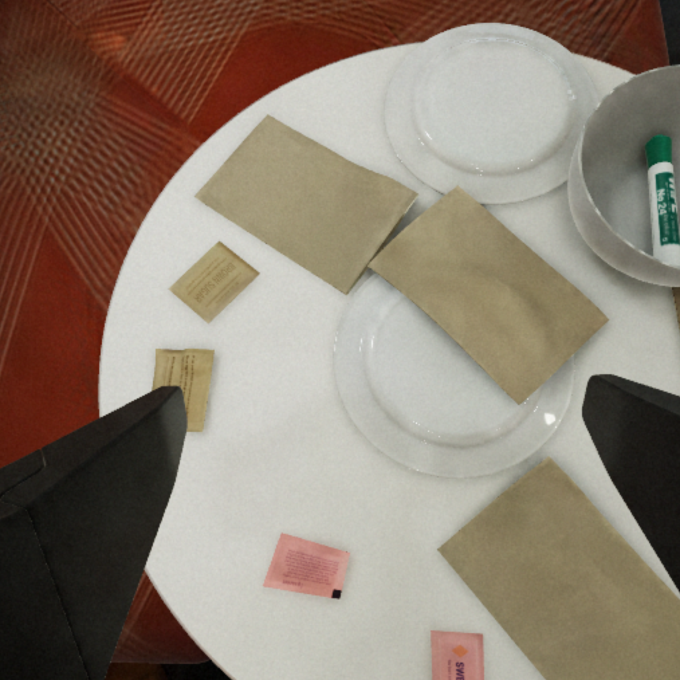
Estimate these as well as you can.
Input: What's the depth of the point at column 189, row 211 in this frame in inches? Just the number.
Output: 18.3
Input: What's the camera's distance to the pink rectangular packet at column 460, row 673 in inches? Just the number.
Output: 13.8
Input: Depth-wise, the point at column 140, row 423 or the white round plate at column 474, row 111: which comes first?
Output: point at column 140, row 423
